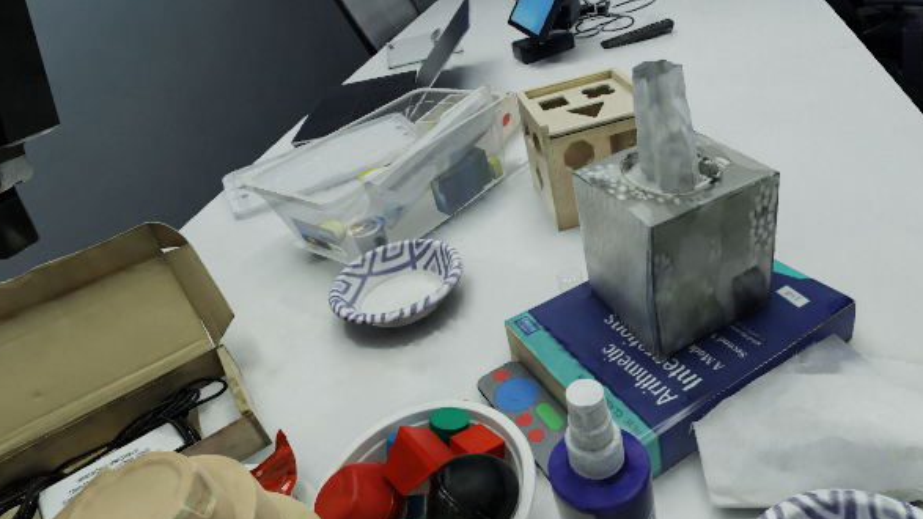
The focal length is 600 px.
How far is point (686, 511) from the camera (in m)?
0.420
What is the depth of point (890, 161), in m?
0.753
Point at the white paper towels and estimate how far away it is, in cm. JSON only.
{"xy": [812, 430], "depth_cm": 41.6}
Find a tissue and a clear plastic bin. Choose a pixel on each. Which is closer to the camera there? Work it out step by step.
Tissue: pixel (654, 84), depth ≈ 41.1 cm
Clear plastic bin: pixel (329, 206), depth ≈ 65.9 cm
Compare the depths: 41.1 < 65.9
Closer to the camera: tissue
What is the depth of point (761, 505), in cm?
40.4
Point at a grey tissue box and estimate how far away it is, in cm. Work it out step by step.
Location: (673, 299)
Edges: (586, 268), (776, 222)
Size in pixels = sqrt((776 - 586)^2 + (268 - 222)^2) = 195 px
Physical size ≈ 16.2 cm
Depth = focal length * physical size / size in pixels = 600 * 16.2 / 195 = 49.8 cm
